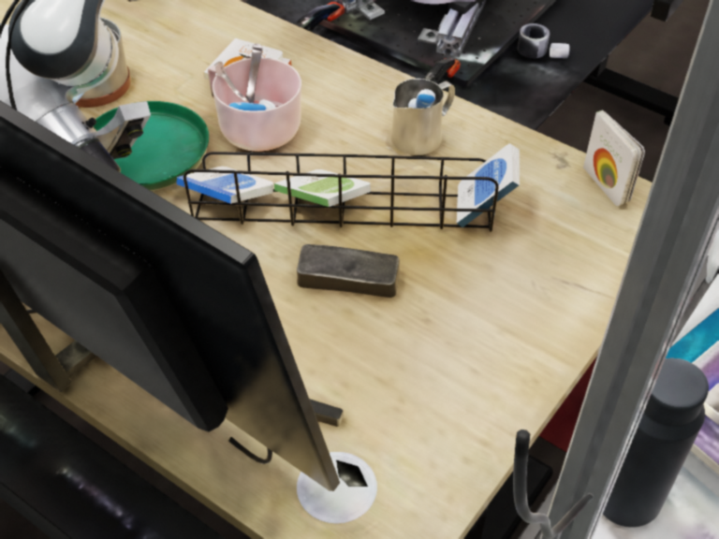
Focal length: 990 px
Of the spot at 377,316 and the black computer monitor at 76,271, the more distant from the viewpoint is the spot at 377,316.
The straight-line distance between the spot at 162,7 and the white book at 608,169 is 0.81 m.
When the silver metal pitcher at 409,136 and the spot at 162,7 are compared by distance to the camera, the closer is the silver metal pitcher at 409,136.
As far as I can tell, the white book at 608,169 is 1.36 m from the camera.
From the lens, the black wire holder at 492,211 is about 1.29 m away.
